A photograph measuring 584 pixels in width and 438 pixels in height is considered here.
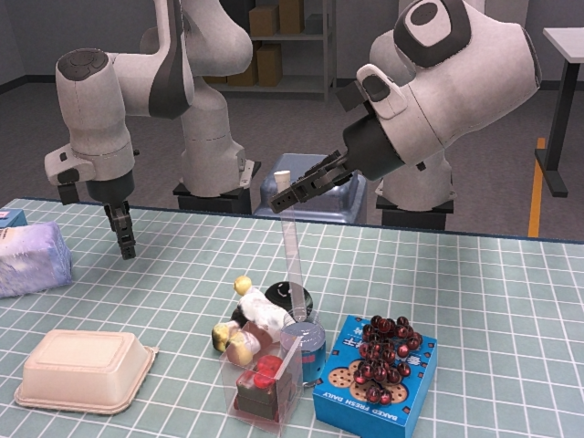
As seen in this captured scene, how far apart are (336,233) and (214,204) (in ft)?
1.11

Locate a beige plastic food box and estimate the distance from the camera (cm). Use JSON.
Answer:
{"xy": [119, 368], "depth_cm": 74.0}

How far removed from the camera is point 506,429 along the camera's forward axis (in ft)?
2.24

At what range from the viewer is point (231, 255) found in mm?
1072

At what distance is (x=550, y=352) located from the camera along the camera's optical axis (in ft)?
2.61

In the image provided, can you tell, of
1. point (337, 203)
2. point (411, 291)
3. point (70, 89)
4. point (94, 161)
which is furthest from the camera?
point (337, 203)

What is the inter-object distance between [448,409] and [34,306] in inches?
28.45

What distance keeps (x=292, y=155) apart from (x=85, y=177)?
2.307 ft

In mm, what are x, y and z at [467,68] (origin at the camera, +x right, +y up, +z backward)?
(187, 160, -567)

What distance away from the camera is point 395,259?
1.03m

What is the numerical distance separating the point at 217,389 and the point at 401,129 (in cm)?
45.0

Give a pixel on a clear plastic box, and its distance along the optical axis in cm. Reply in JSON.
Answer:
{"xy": [260, 378], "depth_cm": 65.1}

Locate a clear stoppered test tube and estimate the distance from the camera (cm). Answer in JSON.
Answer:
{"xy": [288, 226], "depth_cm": 69.3}

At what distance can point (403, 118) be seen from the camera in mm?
591

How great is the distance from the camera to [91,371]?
2.401 ft

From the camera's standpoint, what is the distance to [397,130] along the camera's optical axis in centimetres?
59.4

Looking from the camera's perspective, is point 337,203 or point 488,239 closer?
point 488,239

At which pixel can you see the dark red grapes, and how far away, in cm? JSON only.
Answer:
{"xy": [402, 328], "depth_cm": 72.6}

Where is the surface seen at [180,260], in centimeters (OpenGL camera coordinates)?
(-22.3, -8.3, -106.2)

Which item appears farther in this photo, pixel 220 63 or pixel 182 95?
pixel 220 63

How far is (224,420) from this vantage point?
0.72m
